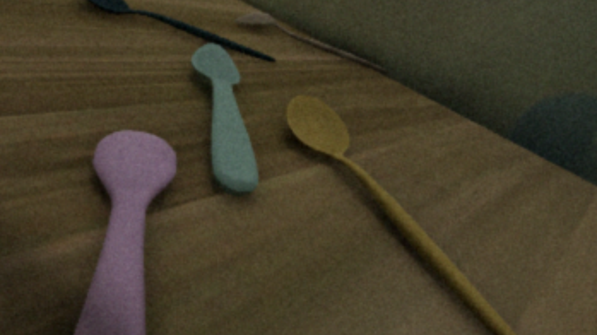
From the viewpoint, the light grey spoon located at (259, 16) is farther than the mint green spoon located at (226, 151) by approximately 251 mm.
From the yellow spoon located at (329, 142) to the light grey spoon located at (259, 16) it is 244 mm.
Depth-wise, of the yellow spoon located at (329, 142) and the pink spoon located at (130, 158), the nearer is the pink spoon.
The distance from the camera to the spot at pixel (190, 31) comes out to 336 mm.
Looking through the camera, the spot at pixel (474, 195) is about 257 mm away.
The spot at pixel (560, 258) is at a depth of 226 mm.
